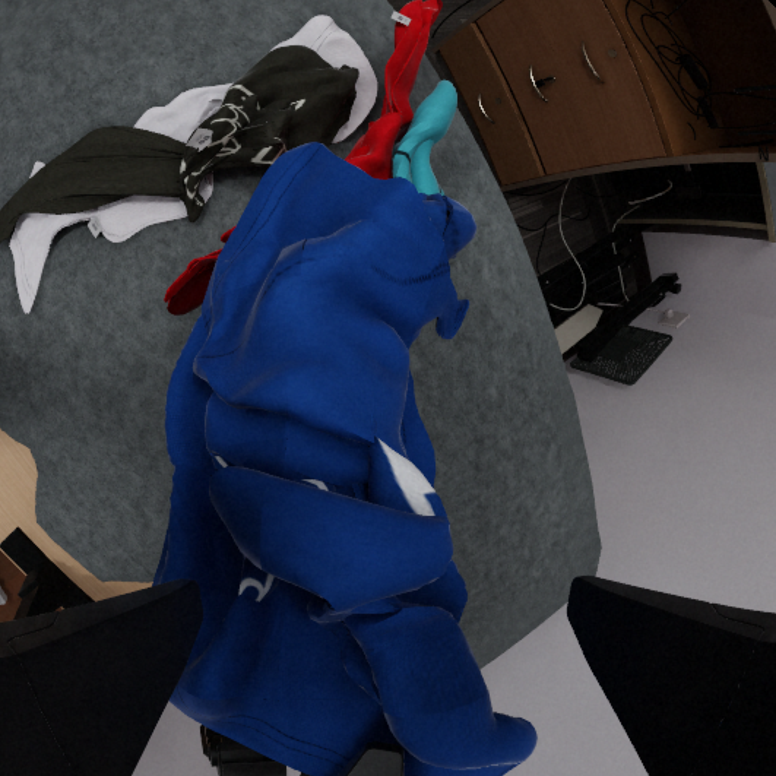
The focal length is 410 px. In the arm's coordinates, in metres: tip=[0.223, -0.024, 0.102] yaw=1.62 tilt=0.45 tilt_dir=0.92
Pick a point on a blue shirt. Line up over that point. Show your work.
Blue shirt: at (328, 244)
Spot straight below the gripper: (368, 576)
Gap right in the image ≈ 0.011 m (as if seen from straight overhead; perspective puts the point's pixel left of the landing spot)
Gap up in the image ≈ 0.081 m
Image right, in the arm's axes = (cos(yaw), sin(yaw)) = (cos(1.62), sin(1.62)) = (-0.049, 0.999)
Image up, in the arm's axes = (-sin(yaw), cos(yaw)) = (-0.999, -0.049)
Move = gap right × image right + gap up × image up = 0.011 × (-0.049, 0.999) + 0.081 × (-0.999, -0.049) = (-0.081, 0.007) m
New position = tip + move = (0.223, -0.024) + (-0.081, 0.007) = (0.142, -0.017) m
Length of the move = √((-0.081)² + 0.007²) = 0.081 m
Already lined up (within 0.02 m)? 0.081 ≥ 0.02, so no
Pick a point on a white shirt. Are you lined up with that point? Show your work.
White shirt: at (157, 208)
Spot straight below the gripper: (368, 576)
Gap right in the image ≈ -0.077 m
Gap up in the image ≈ 0.139 m
Image right, in the arm's axes = (cos(yaw), sin(yaw)) = (cos(1.62), sin(1.62)) = (-0.049, 0.999)
Image up, in the arm's axes = (-sin(yaw), cos(yaw)) = (-0.999, -0.049)
Move = gap right × image right + gap up × image up = -0.077 × (-0.049, 0.999) + 0.139 × (-0.999, -0.049) = (-0.135, -0.084) m
New position = tip + move = (0.223, -0.024) + (-0.135, -0.084) = (0.088, -0.108) m
Length of the move = √((-0.135)² + (-0.084)²) = 0.159 m
Lined up (within 0.02 m)? 0.159 ≥ 0.02, so no
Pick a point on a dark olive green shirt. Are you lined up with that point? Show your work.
Dark olive green shirt: at (294, 92)
Spot straight below the gripper: (368, 576)
Gap right in the image ≈ 0.025 m (as if seen from straight overhead; perspective puts the point's pixel left of the landing spot)
Gap up in the image ≈ 0.222 m
Image right, in the arm's axes = (cos(yaw), sin(yaw)) = (cos(1.62), sin(1.62)) = (-0.049, 0.999)
Image up, in the arm's axes = (-sin(yaw), cos(yaw)) = (-0.999, -0.049)
Move = gap right × image right + gap up × image up = 0.025 × (-0.049, 0.999) + 0.222 × (-0.999, -0.049) = (-0.223, 0.014) m
New position = tip + move = (0.223, -0.024) + (-0.223, 0.014) = (0.000, -0.010) m
Length of the move = √((-0.223)² + 0.014²) = 0.223 m
Lined up (within 0.02 m)? 0.223 ≥ 0.02, so no
